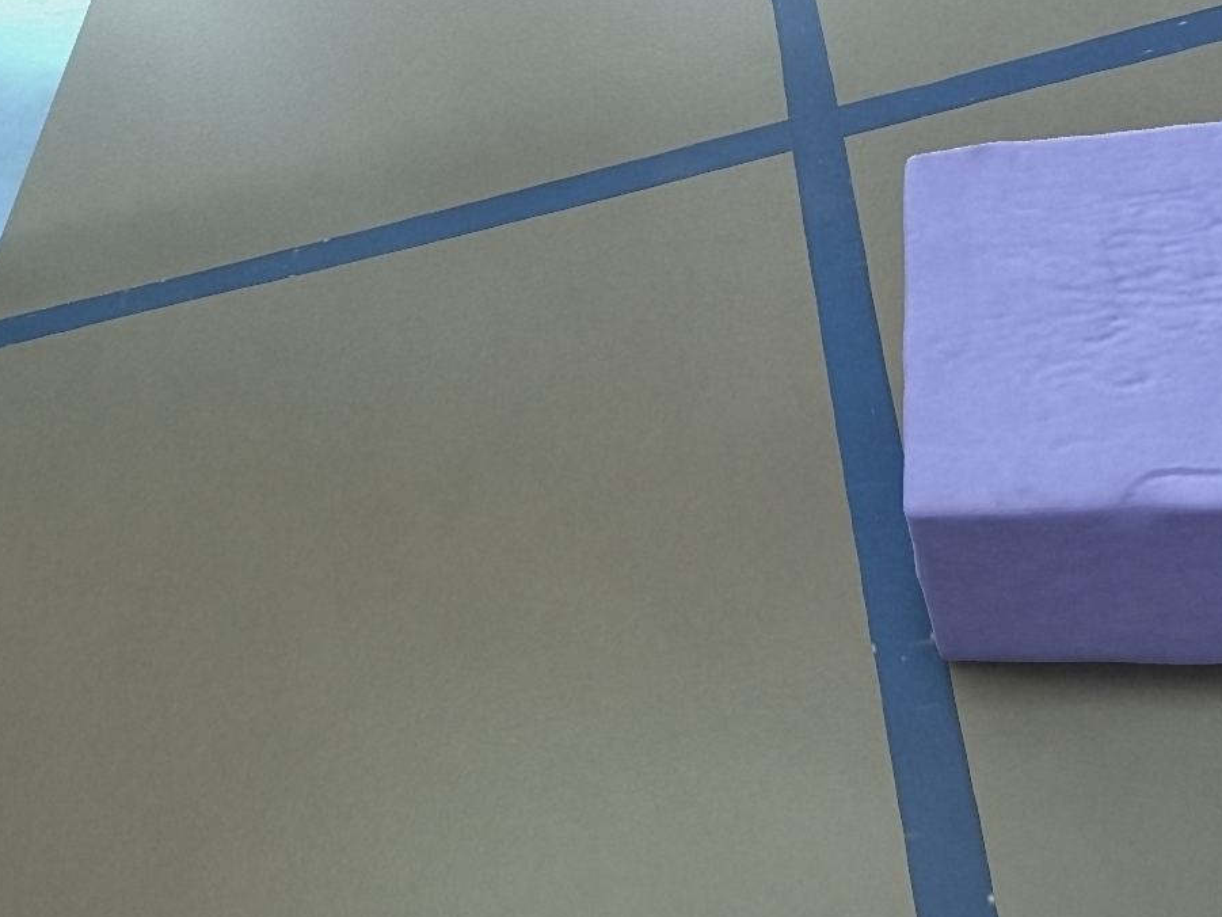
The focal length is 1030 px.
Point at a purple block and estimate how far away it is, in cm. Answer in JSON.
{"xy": [1135, 337], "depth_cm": 13.0}
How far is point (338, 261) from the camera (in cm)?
26.8
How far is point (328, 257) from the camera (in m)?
0.270
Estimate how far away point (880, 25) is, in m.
0.260
